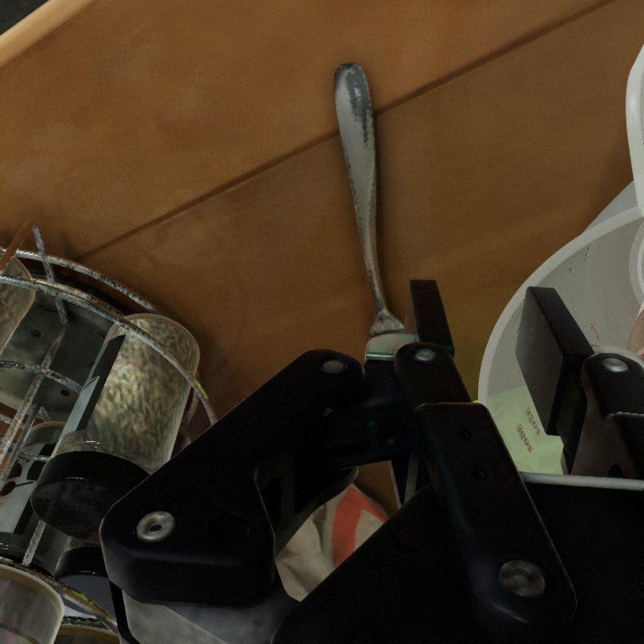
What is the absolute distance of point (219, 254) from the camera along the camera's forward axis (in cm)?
28.1

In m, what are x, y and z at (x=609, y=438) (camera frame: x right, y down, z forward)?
(0.048, 0.020, 0.105)

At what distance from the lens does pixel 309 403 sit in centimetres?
10.9

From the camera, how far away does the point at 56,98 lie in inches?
9.31

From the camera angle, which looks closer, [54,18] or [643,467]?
[643,467]

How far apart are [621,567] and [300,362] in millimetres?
63

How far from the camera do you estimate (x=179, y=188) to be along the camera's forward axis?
0.852 ft

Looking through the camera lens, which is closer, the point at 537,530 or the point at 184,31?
the point at 537,530

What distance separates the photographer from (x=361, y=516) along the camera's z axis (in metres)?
0.350

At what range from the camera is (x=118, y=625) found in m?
0.092

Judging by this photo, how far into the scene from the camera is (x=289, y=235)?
0.894ft

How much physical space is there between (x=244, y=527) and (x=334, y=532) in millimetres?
265

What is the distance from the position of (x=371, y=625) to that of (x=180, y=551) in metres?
0.026

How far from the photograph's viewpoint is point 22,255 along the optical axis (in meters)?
0.266

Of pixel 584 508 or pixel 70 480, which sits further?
pixel 70 480

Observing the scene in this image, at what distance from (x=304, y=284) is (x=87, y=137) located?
0.110 metres

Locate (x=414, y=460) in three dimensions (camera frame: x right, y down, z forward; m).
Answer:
(0.016, 0.024, 0.107)
